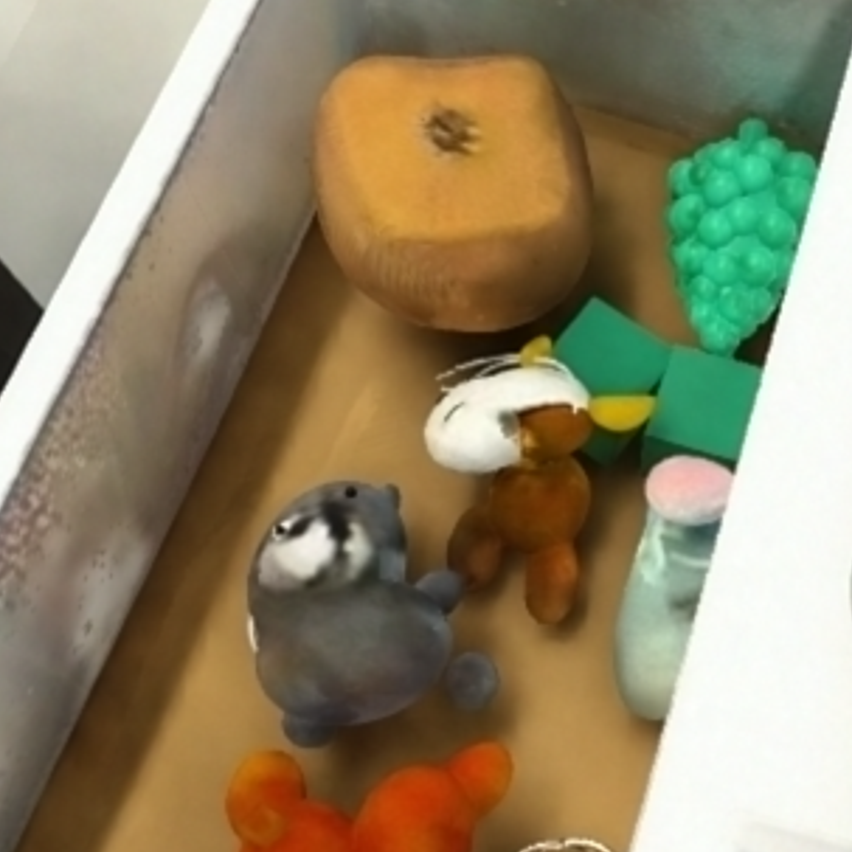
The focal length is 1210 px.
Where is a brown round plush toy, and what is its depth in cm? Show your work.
Location: (434, 212)
Opposite edges: (315, 196), (592, 190)
Size in the image = sqrt((592 - 315)^2 + (196 - 190)^2) = 277 px
Real size ≈ 7.4 cm
Distance from the camera = focal length * real size / size in the image = 1210 * 7.4 / 277 = 32.3 cm
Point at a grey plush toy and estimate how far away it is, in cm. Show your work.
Location: (313, 670)
Opposite edges: (330, 484), (387, 716)
Size in the image = sqrt((387 - 330)^2 + (716 - 484)^2) = 239 px
Real size ≈ 5.9 cm
Distance from the camera = focal length * real size / size in the image = 1210 * 5.9 / 239 = 29.9 cm
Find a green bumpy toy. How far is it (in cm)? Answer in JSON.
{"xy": [732, 237], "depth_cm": 34.1}
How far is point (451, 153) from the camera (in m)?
0.314
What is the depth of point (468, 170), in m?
0.314
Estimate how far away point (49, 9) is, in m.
1.049
